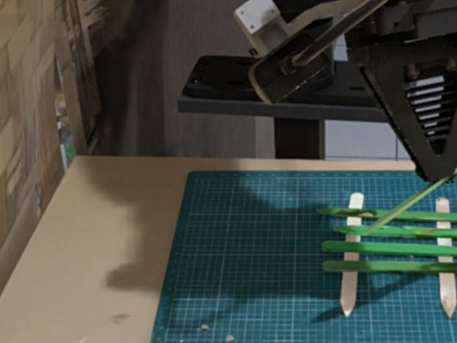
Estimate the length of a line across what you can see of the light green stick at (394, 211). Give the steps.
Actual size: about 5.6 cm
Edge pixels: (363, 234), (442, 178)
Size in pixels = sqrt((442 - 363)^2 + (234 - 178)^2) = 97 px
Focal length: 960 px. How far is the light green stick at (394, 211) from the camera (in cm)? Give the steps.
Depth = focal length * actual size / size in pixels = 960 * 5.6 / 97 = 55.4 cm
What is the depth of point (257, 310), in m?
0.624
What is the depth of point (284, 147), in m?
0.893
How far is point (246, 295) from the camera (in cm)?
63.7
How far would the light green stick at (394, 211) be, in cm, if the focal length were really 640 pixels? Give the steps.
Depth = focal length * actual size / size in pixels = 640 * 5.6 / 97 = 36.9 cm
